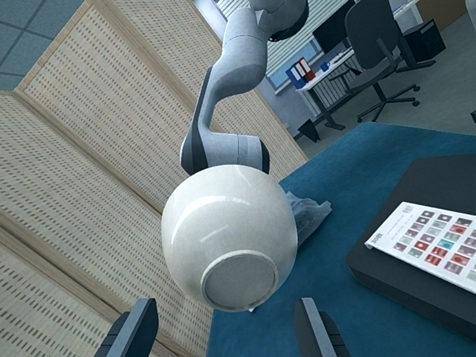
which closer to hand, the cream bowl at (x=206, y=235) or the white box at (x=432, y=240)	the cream bowl
the spot at (x=266, y=189) along-axis offset from the jaw tips	61 mm
the spot at (x=266, y=189) left or right of hand	right
